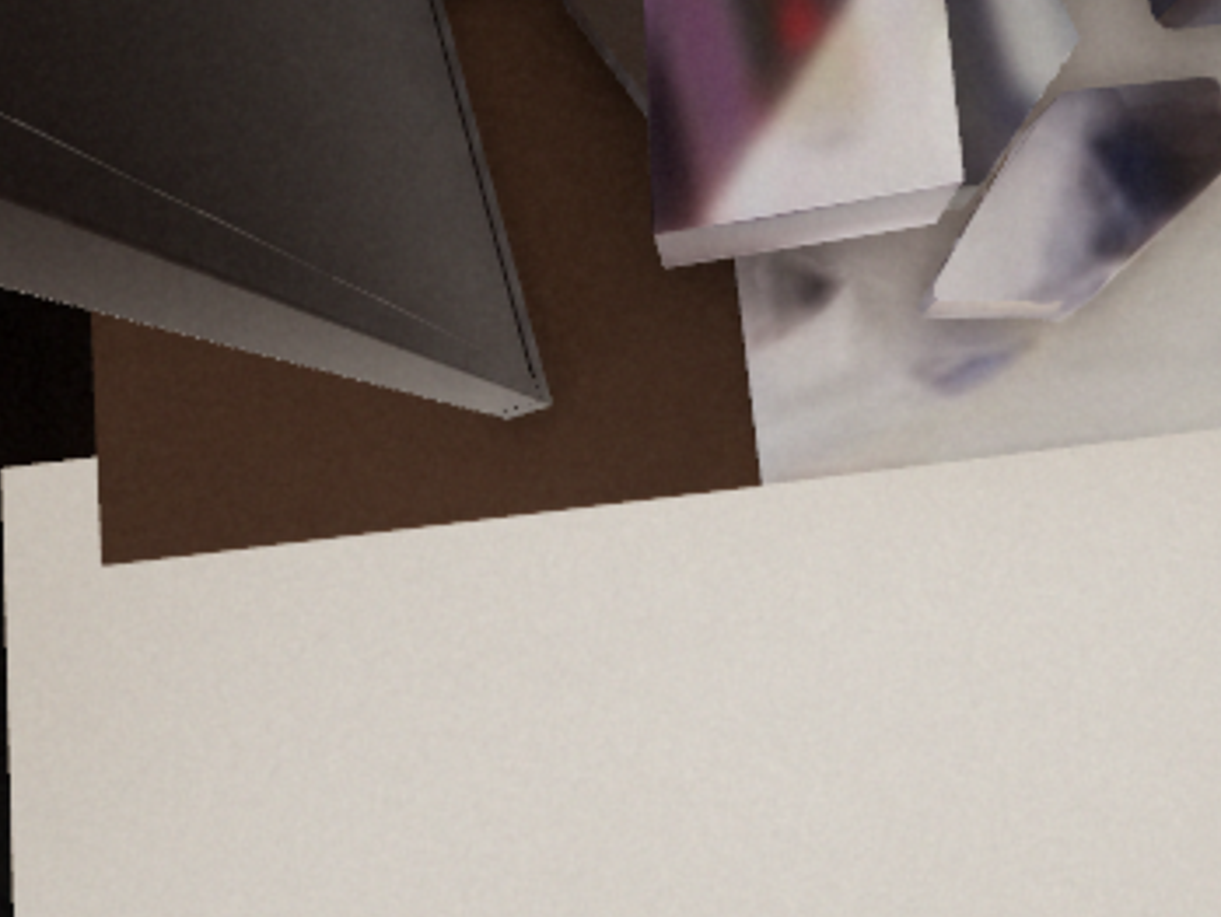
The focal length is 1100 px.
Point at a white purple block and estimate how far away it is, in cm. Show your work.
Location: (1156, 148)
Opposite edges: (945, 318), (1202, 77)
Size in pixels = sqrt((1202 - 945)^2 + (318 - 77)^2) = 352 px
Real size ≈ 12.0 cm
Depth = focal length * real size / size in pixels = 1100 * 12.0 / 352 = 37.5 cm
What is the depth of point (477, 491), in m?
0.379
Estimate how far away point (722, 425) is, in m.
0.381
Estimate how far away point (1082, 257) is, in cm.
36.4
